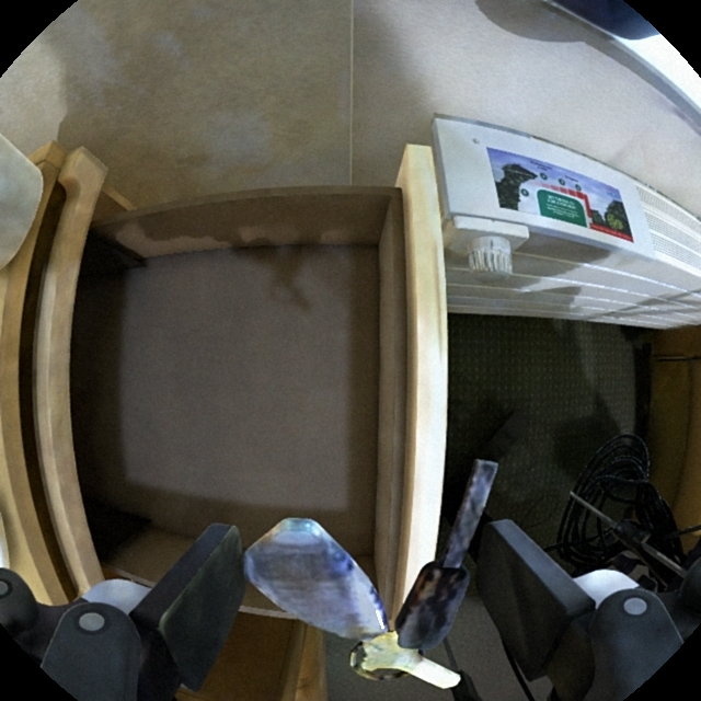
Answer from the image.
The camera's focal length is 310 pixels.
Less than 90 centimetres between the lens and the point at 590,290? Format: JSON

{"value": true}

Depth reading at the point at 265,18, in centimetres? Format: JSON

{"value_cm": 12.7}

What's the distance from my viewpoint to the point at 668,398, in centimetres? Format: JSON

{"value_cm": 66.9}

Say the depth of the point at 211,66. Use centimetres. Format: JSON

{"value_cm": 16.7}

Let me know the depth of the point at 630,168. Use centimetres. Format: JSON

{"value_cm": 23.2}

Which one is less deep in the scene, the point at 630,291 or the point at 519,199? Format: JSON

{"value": "point at 519,199"}

